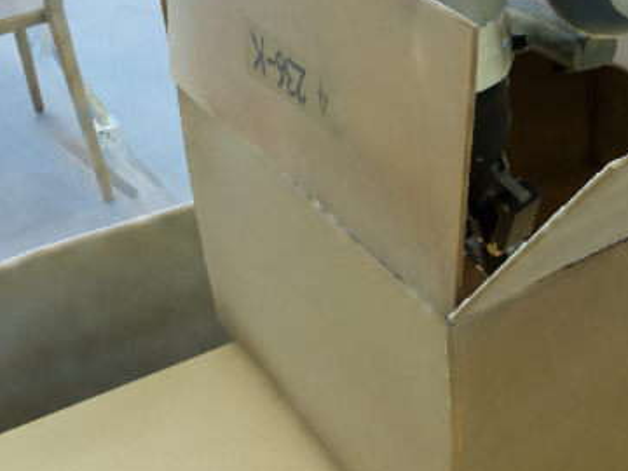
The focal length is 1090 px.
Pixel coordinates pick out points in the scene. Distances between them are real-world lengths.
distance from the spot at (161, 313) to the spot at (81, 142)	163.8 cm
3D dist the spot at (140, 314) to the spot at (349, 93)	55.2 cm
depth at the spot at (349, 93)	59.6 cm
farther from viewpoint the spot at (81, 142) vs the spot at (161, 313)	the spot at (81, 142)
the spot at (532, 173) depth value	110.9 cm
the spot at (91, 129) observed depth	234.0 cm
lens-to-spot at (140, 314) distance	108.8 cm
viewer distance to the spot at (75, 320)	104.7 cm
